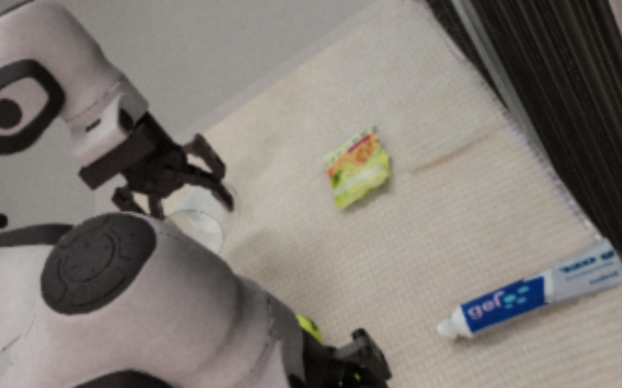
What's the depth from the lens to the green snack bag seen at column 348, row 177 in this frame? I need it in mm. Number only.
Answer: 997
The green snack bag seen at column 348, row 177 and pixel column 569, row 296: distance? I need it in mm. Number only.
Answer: 358
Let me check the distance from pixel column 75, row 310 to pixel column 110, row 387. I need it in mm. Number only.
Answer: 58
